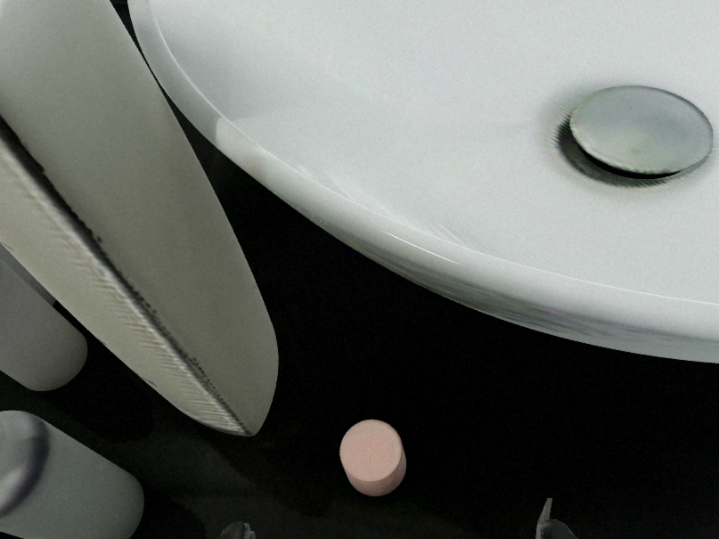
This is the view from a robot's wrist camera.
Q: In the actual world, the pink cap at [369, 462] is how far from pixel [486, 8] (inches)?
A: about 9.7 inches
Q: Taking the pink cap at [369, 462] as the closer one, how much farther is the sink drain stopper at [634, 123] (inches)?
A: about 2.8 inches
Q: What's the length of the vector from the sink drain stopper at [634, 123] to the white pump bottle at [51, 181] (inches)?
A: about 10.3 inches
